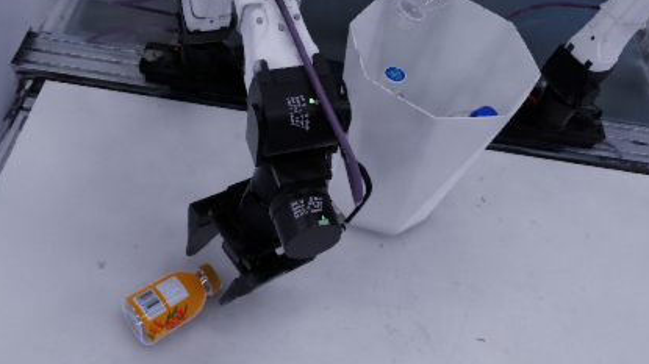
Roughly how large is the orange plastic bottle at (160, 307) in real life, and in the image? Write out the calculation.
Actual size ≈ 11.8 cm
Endpoints: (129, 326), (211, 277)
Size in pixels = √((211 - 129)² + (326 - 277)²) = 96 px
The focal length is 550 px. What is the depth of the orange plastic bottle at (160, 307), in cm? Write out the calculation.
Distance = focal length · actual size / size in pixels = 550 · 11.8 / 96 = 67.6 cm
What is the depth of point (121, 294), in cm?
72.7
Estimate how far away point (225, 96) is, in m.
0.942
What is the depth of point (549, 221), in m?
0.877
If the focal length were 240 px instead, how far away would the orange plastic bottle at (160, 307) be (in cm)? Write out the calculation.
Distance = focal length · actual size / size in pixels = 240 · 11.8 / 96 = 29.5 cm
